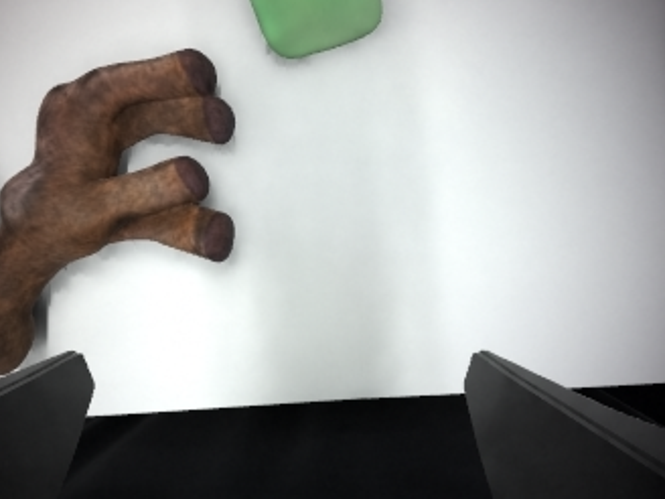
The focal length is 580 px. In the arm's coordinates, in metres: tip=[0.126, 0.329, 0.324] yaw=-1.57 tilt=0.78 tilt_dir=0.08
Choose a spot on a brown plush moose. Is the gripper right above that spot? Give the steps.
Brown plush moose: pixel (39, 209)
Going straight down, the gripper lands at: (331, 286)
Offset right in the image ≈ -0.163 m
Offset up in the image ≈ 0.047 m
Image right, in the arm's axes = (cos(yaw), sin(yaw)) = (cos(-1.57), sin(-1.57)) = (0.001, -1.000)
Image up, in the arm's axes = (-sin(yaw), cos(yaw)) = (1.000, 0.001)
Move = offset right × image right + offset up × image up = -0.163 × (0.001, -1.000) + 0.047 × (1.000, 0.001) = (0.047, 0.163) m
New position = tip + move = (0.126, 0.329) + (0.047, 0.163) = (0.173, 0.492) m
Length of the move = √(0.047² + 0.163²) = 0.170 m
Lined up (within 0.02 m)? 0.170 ≥ 0.02, so no
